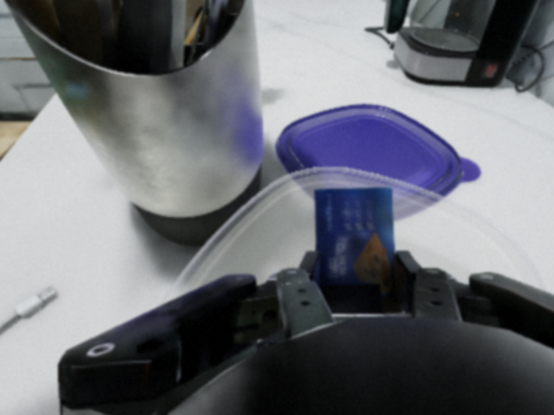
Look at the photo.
- Estimate the real-world distance between the spot at pixel (x=324, y=286) and the spot at pixel (x=138, y=196).
- 116 millimeters.
- Tell me how far it is between the spot at pixel (x=139, y=170) and the spot at pixel (x=244, y=89).
- 66 millimeters.
- For this photo, is the spot at pixel (x=163, y=24) or the spot at pixel (x=244, y=89) closer to the camera?
- The spot at pixel (x=163, y=24).
- ok so the spot at pixel (x=138, y=196) and the spot at pixel (x=214, y=132), which one is further away from the camera in this shot
- The spot at pixel (x=138, y=196).
- Measure how far the spot at pixel (x=163, y=24) and the spot at pixel (x=177, y=344) are from each other.
- 117 millimeters.
- Depth estimate for the spot at pixel (x=177, y=344), please.
- 81 millimeters.
